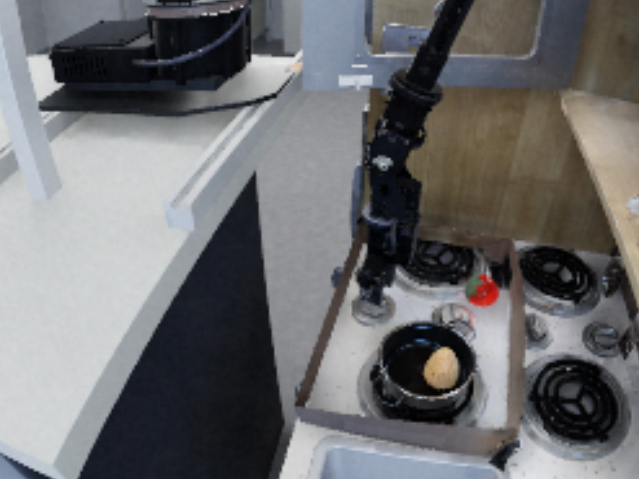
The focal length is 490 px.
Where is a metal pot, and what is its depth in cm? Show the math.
Pixel: (407, 356)
Opposite edges: (378, 363), (476, 363)
Size in the image = 476 - 378 = 98 px
True size ≈ 9.9 cm
Distance = focal length · true size / size in the image = 490 · 9.9 / 98 = 49.5 cm
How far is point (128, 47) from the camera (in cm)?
35.2
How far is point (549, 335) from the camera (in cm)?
55.0
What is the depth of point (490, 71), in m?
0.495
